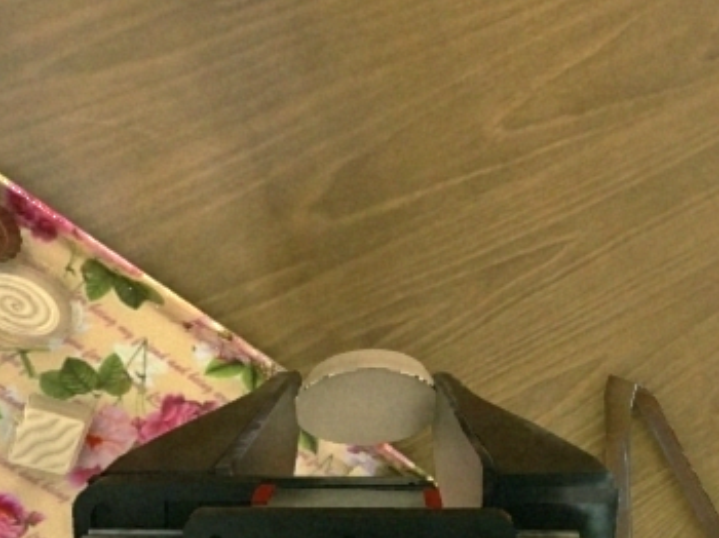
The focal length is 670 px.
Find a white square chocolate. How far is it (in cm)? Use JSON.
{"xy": [52, 446], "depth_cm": 28.1}
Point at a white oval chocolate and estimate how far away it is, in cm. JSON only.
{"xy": [366, 395], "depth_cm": 18.4}
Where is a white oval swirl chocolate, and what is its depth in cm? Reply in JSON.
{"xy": [21, 315], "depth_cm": 27.3}
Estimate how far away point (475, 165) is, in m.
0.349
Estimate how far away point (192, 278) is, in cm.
31.1
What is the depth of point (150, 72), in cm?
29.5
